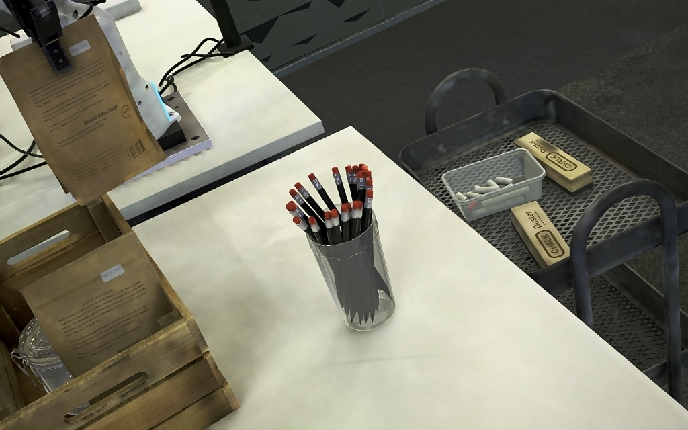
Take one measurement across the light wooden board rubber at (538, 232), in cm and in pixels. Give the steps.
Actual size ~ 5.1 cm
Endpoints: (522, 243), (552, 224)
Apparent size = sqrt((552 - 522)**2 + (243 - 224)**2) = 36 px
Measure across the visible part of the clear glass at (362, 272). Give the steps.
Actual size ~ 7.1 cm
Endpoints: (327, 285), (386, 264)
Apparent size = sqrt((386 - 327)**2 + (285 - 264)**2) = 63 px
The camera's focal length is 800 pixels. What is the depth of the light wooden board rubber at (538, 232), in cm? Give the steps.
Depth = focal length * actual size / apparent size = 800 * 5.1 / 36 = 113.3 cm
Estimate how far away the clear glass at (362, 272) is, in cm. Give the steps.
Depth = focal length * actual size / apparent size = 800 * 7.1 / 63 = 90.2 cm
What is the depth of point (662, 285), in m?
1.858
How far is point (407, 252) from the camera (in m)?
1.016
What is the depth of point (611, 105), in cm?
253.6
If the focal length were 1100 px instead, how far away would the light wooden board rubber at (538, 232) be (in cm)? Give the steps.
Depth = focal length * actual size / apparent size = 1100 * 5.1 / 36 = 155.8 cm
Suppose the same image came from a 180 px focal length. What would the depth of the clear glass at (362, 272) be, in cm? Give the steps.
Depth = focal length * actual size / apparent size = 180 * 7.1 / 63 = 20.3 cm
